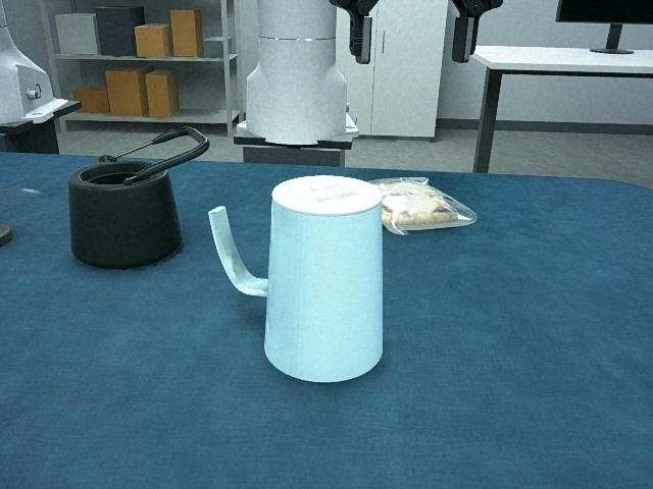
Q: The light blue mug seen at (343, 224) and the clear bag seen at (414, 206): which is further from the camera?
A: the clear bag
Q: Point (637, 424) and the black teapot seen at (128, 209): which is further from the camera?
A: the black teapot seen at (128, 209)
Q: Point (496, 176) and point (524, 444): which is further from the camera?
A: point (496, 176)
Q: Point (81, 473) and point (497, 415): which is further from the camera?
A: point (497, 415)
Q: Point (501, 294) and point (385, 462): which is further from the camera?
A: point (501, 294)
